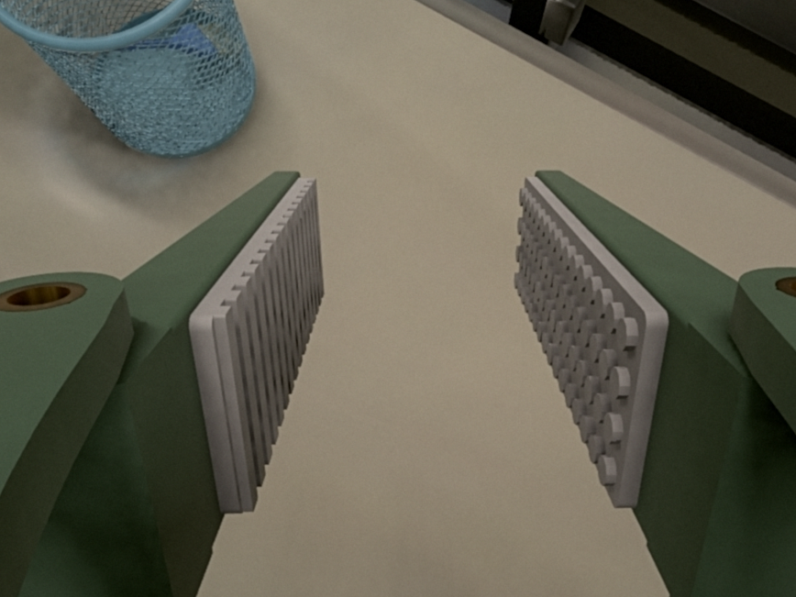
What is the forward (approach-axis) distance from the jaw tips to pixel <316, 366>?
=> 16.6 centimetres
Given the gripper's current pointing direction, how far ahead of the fingertips is the blue mesh container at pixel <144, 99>?
=> 18.3 centimetres
what move, relative to the hand itself, reaches pixel <402, 299>
=> 0.5 centimetres to the left, 8.0 centimetres down, 18.5 centimetres forward
Please say whether the blue mesh container lies to the right of the robot's hand.
=> no
The gripper should point straight at pixel <316, 366>. How far must it move in each in-plane direction?
=> 4.6 centimetres to the left, 10.7 centimetres down
